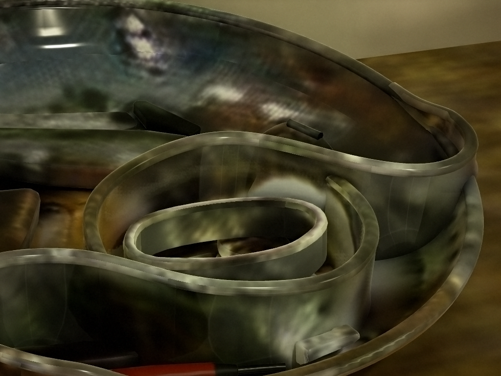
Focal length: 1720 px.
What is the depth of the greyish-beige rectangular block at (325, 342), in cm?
58.2
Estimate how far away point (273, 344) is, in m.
0.566
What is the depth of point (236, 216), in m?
0.640
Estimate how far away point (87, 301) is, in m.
0.568
